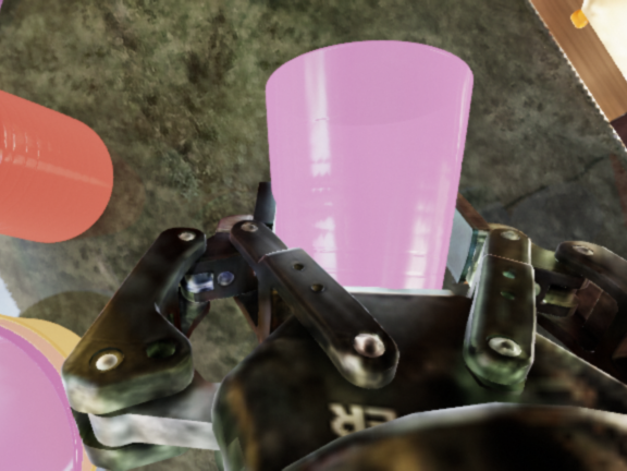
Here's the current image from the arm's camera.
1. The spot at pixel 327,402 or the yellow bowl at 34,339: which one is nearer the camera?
the spot at pixel 327,402
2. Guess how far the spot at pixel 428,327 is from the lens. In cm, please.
9.2 centimeters
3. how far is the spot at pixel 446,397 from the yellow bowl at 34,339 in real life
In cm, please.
17.4 centimeters
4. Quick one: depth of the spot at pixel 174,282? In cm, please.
9.8 centimeters
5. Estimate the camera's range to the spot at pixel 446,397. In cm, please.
7.6 centimeters
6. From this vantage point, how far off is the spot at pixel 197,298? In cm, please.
12.0 centimeters
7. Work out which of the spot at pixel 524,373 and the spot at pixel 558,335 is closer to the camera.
the spot at pixel 524,373
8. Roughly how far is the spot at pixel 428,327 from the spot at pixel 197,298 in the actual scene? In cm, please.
6.7 centimeters
